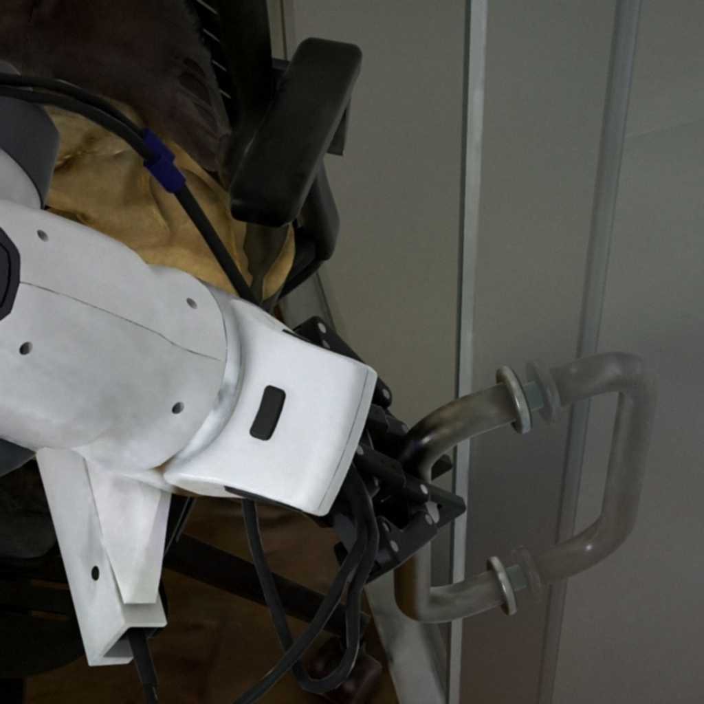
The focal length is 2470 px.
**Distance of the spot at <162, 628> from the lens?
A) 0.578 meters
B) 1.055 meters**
B) 1.055 meters

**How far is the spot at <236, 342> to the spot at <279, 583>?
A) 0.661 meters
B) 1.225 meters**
B) 1.225 meters

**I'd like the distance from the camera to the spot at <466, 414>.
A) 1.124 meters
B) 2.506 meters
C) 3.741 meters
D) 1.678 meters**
A) 1.124 meters

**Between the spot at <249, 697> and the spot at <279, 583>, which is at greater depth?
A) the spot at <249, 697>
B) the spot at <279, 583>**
B) the spot at <279, 583>

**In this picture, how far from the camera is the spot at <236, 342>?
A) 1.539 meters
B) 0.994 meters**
B) 0.994 meters

